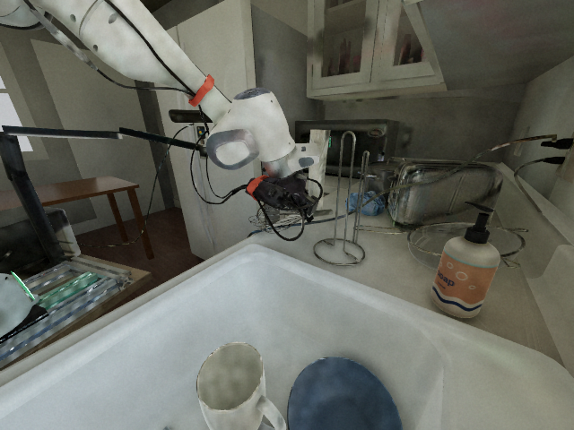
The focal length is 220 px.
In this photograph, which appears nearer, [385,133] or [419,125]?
[385,133]

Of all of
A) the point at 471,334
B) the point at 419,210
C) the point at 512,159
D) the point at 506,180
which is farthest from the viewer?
the point at 512,159

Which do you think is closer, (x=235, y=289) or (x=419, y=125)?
(x=235, y=289)

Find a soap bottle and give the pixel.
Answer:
(456,279)

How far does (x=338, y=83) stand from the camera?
1.22 metres

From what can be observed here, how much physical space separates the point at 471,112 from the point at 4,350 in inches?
75.01

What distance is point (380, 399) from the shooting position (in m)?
0.36

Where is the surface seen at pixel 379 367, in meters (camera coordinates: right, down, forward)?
(0.166, 0.274, 0.387)

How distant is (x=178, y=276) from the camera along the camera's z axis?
0.46 meters

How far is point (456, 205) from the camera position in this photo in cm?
58.2

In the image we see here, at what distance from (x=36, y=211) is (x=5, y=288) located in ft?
0.93

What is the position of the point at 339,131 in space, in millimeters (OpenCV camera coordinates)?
(298, -476, 1228)

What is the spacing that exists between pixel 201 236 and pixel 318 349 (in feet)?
5.11

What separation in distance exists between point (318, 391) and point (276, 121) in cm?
51.3

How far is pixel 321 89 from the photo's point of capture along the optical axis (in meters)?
1.29

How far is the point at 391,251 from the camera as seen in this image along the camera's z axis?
1.760 feet

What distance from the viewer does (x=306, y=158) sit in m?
0.46

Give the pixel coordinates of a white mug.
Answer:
[241,388]

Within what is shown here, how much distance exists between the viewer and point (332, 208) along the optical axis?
0.83 metres
